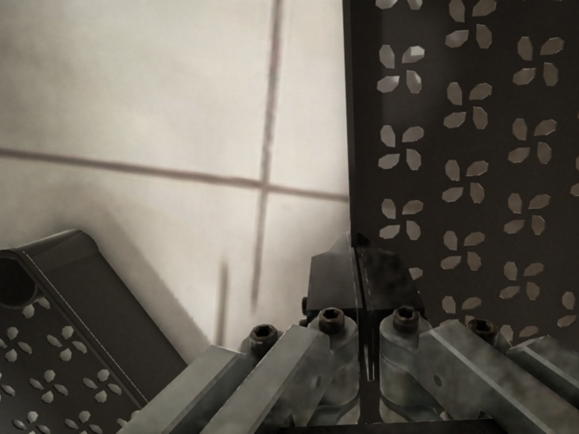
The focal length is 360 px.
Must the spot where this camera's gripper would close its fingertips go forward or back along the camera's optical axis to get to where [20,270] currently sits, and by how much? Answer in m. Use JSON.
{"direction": "forward", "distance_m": 0.026}

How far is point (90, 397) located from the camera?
20.0 cm

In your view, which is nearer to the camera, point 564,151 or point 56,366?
point 564,151

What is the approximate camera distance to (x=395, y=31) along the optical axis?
0.127m

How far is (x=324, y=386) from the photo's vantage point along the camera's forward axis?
0.062 m

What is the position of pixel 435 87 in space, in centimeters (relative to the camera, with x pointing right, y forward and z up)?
(5.5, 12.9, 4.8)

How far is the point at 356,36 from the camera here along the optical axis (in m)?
0.129

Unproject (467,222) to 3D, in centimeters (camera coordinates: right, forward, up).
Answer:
(7.2, 13.8, -0.2)

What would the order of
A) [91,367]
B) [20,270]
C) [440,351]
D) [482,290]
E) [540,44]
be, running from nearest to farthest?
[440,351], [540,44], [482,290], [20,270], [91,367]

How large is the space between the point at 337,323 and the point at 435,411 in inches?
1.05

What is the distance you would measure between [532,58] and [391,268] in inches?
3.90

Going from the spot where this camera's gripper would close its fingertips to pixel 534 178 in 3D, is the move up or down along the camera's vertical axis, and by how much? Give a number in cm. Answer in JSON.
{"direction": "up", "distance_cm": 2.3}

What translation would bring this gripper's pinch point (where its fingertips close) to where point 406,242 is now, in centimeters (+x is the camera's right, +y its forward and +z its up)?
(2.4, 0.6, -0.3)

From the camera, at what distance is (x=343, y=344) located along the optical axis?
6.6 centimetres

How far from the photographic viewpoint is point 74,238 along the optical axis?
173 mm

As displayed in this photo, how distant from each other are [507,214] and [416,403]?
0.323 ft

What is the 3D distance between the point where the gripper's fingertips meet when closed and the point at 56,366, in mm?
169

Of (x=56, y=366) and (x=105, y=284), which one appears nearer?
(x=105, y=284)

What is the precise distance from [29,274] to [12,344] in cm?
8.1

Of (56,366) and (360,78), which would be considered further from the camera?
(56,366)

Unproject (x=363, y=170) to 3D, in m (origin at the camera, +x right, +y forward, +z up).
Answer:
(0.030, 0.139, 0.018)

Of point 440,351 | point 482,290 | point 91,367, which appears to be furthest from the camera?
point 91,367

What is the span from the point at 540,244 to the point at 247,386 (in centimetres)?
13.9

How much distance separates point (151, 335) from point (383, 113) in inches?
5.80

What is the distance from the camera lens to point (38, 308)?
191 millimetres

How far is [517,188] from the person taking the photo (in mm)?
133

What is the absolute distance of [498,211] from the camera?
0.136 meters
